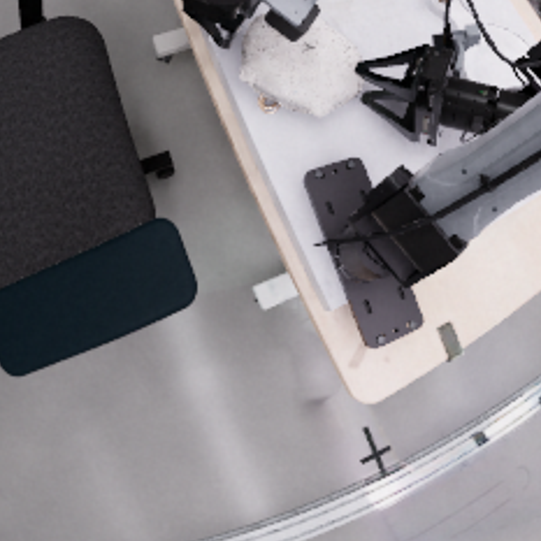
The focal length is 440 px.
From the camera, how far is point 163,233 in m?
0.387

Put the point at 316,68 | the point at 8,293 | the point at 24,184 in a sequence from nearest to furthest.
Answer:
the point at 8,293, the point at 316,68, the point at 24,184

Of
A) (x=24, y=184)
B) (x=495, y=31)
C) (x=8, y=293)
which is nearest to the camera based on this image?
(x=8, y=293)

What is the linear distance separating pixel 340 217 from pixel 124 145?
384mm

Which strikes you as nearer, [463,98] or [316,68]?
[463,98]

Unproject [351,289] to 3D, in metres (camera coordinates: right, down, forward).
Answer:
(0.082, 0.020, 0.441)

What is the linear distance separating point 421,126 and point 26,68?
25.38 inches

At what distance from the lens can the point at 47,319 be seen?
14.82 inches

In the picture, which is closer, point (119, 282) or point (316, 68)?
point (119, 282)

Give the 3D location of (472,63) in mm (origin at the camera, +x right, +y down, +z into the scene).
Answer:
(273, -272, 498)

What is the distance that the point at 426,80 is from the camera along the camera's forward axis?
376 mm

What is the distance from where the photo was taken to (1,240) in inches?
23.35

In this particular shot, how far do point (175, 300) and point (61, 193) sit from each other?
355 millimetres

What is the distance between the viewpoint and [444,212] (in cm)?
28.1

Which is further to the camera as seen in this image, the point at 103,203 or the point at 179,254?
the point at 103,203

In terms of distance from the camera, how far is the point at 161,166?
98.7 centimetres

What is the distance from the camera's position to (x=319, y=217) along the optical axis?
44.3 cm

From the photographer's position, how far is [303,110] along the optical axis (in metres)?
0.458

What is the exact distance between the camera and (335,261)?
0.442m

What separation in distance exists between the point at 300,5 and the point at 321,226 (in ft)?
0.727

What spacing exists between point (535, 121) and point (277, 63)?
1.037 feet

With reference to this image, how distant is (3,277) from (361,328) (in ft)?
1.707

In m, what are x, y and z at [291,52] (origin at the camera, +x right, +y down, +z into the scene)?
(0.020, -0.243, 0.447)
